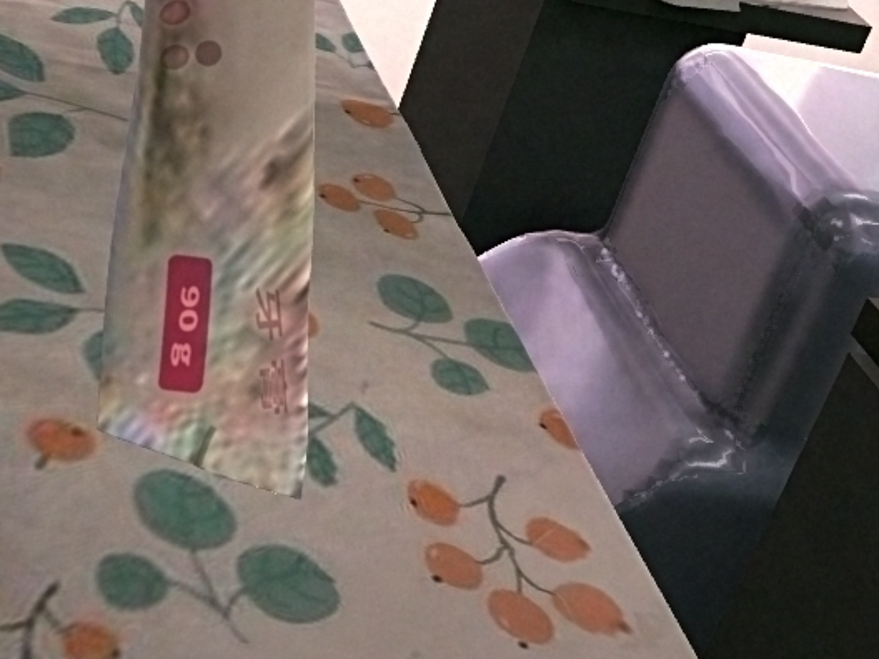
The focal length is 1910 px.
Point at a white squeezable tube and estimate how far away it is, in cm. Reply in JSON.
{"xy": [207, 262], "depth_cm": 38.7}
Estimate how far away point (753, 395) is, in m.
0.938
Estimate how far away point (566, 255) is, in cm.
108.7
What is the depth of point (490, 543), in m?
0.603
